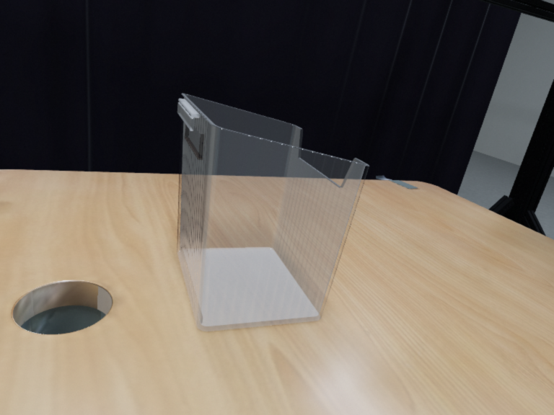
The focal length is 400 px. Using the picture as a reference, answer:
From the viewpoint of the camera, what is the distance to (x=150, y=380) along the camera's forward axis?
18.7 centimetres

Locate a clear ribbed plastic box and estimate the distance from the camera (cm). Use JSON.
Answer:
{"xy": [270, 227], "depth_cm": 20.8}

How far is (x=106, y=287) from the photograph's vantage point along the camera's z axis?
248 mm

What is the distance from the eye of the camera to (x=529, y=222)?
5.471 feet

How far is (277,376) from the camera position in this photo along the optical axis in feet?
0.66

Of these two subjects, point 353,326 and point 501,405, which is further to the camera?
point 353,326

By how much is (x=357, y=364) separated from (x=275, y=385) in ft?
0.16

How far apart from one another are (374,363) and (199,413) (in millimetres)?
100

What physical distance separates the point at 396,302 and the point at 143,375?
0.18 meters

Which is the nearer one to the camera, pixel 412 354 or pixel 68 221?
pixel 412 354

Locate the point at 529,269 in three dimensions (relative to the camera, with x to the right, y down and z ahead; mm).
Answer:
(237, 58, 380)

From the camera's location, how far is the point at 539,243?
45.4 cm

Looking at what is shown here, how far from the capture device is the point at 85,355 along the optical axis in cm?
19.5

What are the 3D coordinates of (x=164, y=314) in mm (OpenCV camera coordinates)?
(-65, 62, 233)

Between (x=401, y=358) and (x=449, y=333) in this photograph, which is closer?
(x=401, y=358)

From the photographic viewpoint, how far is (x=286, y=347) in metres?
0.22

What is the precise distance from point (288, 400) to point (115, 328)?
99 mm

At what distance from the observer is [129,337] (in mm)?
211
